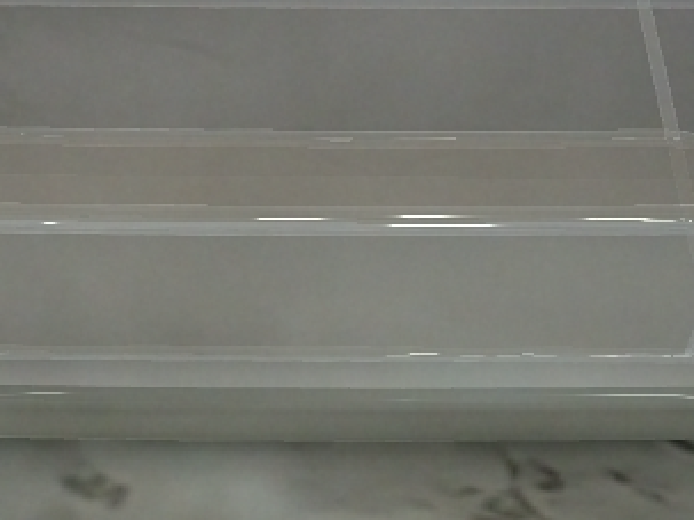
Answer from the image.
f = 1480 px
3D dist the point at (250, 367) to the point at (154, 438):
0.012 m.
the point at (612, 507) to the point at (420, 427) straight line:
0.019 m.
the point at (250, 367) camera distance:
0.139 m.
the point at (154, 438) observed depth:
0.141 m.
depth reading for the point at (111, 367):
0.138 m.
